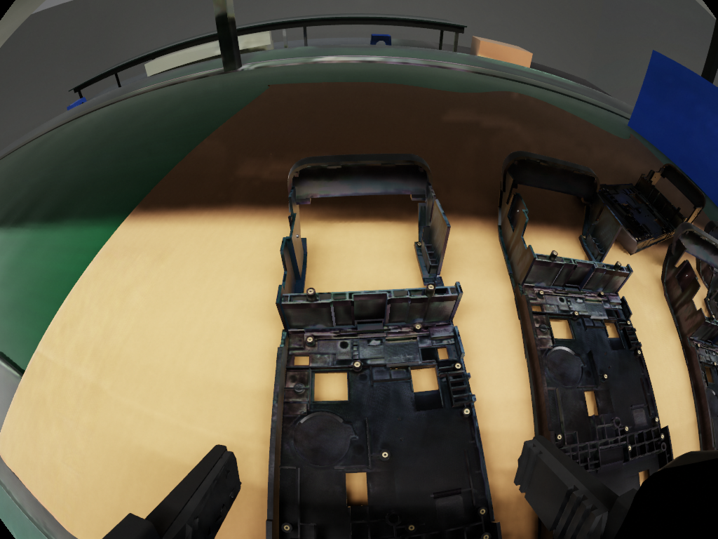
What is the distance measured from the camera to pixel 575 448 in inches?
3.21

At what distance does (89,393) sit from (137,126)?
19.33 inches

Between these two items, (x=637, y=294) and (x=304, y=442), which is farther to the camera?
(x=637, y=294)

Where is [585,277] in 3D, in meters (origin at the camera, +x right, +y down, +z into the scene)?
(0.127, 0.005, 0.136)

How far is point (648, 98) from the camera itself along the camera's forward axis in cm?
37.3

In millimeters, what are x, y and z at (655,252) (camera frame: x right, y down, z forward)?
(263, -15, 173)

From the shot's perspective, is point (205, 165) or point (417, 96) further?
point (417, 96)

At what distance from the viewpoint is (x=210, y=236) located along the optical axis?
181mm

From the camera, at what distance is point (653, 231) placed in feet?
0.606

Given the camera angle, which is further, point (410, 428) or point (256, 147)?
point (256, 147)

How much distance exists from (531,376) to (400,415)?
6.1 centimetres

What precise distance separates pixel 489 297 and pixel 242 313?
0.125 m

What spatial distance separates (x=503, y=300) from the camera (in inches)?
5.62

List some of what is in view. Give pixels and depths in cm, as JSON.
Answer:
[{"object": "black plastic housing", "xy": [424, 480], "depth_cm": 8.3}]

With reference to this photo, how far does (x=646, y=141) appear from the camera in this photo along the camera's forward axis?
418mm

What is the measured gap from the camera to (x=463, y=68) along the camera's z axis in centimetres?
61.2

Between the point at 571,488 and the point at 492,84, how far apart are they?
0.661 meters

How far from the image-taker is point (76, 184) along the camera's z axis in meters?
0.275
